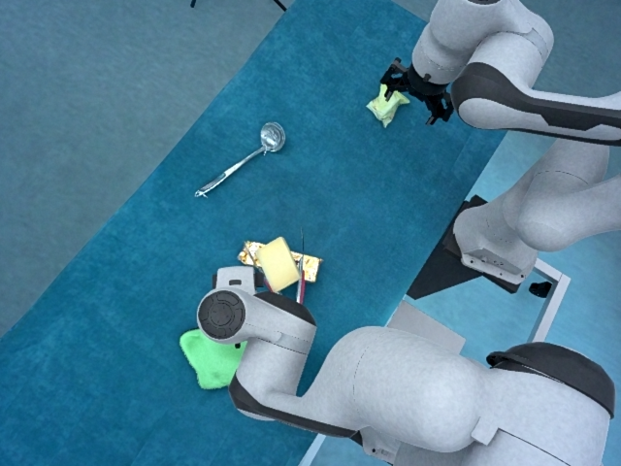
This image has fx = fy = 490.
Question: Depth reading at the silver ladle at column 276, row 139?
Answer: Depth: 124.6 centimeters.

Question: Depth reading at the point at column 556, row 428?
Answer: Depth: 43.7 centimeters.

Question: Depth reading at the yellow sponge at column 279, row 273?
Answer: Depth: 109.1 centimeters.

